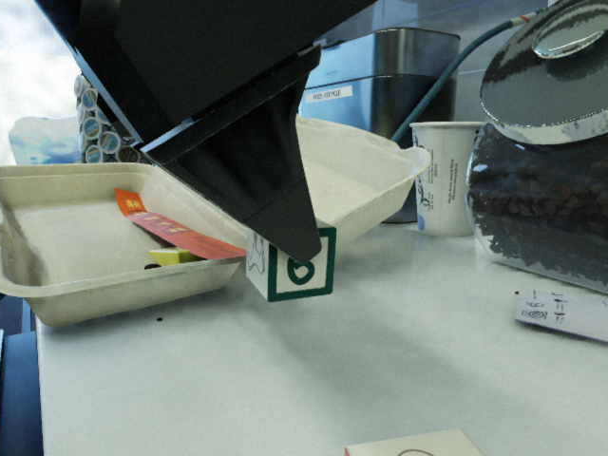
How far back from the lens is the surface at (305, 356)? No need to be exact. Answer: 8 in
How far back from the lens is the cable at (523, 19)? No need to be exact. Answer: 20 in
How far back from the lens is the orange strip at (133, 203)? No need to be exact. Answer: 16 in
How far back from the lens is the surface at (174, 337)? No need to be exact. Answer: 9 in
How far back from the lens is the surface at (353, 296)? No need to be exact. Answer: 11 in
